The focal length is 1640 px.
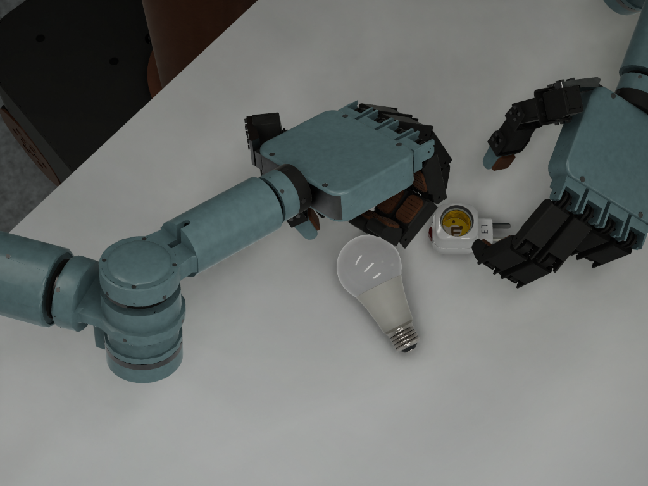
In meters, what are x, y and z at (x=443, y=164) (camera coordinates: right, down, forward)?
(0.108, -0.070, 1.475)

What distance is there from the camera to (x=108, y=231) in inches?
62.59

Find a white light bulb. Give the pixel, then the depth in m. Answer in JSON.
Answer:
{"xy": [364, 266], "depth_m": 1.513}

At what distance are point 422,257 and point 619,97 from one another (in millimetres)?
265

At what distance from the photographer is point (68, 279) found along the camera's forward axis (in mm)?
1283

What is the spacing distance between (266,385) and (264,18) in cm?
38.6

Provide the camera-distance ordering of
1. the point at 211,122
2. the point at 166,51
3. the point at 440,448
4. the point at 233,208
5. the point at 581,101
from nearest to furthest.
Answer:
the point at 233,208 → the point at 581,101 → the point at 440,448 → the point at 211,122 → the point at 166,51

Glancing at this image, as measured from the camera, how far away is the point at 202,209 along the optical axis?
50.71 inches

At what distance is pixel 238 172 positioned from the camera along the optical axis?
1.610m

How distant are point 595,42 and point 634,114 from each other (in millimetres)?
244

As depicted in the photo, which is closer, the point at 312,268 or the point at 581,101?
the point at 581,101

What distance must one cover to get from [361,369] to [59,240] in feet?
1.046

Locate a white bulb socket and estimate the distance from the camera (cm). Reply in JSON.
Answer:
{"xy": [451, 226], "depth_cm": 157.4}

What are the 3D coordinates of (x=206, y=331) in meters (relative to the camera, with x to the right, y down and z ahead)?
(-0.112, 0.084, 1.555)

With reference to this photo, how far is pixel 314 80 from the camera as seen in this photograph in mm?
1643

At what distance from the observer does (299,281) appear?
1572mm

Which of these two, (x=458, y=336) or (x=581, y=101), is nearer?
(x=581, y=101)

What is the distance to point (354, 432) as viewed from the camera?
1522mm

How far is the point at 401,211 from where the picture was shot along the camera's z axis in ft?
4.605
